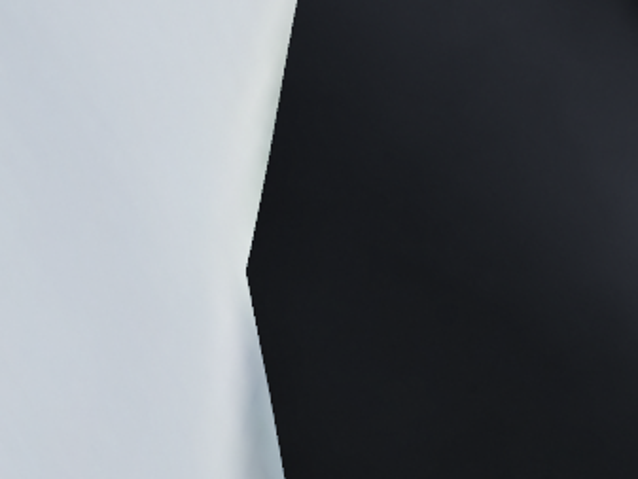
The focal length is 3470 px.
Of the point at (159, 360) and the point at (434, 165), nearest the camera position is the point at (159, 360).
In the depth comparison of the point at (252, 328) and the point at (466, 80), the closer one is the point at (252, 328).
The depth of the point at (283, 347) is 42.2 centimetres.
